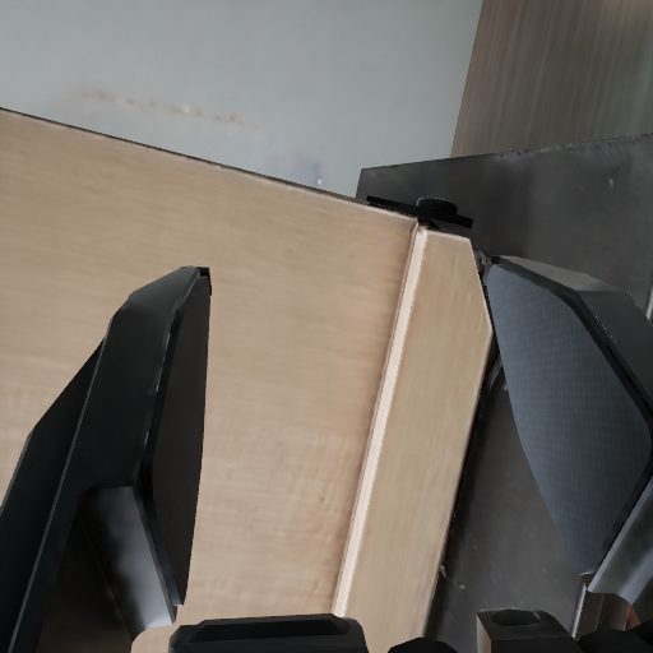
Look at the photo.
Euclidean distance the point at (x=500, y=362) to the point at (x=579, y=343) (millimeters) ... 155
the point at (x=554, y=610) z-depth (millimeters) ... 195
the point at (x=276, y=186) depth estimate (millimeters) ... 213
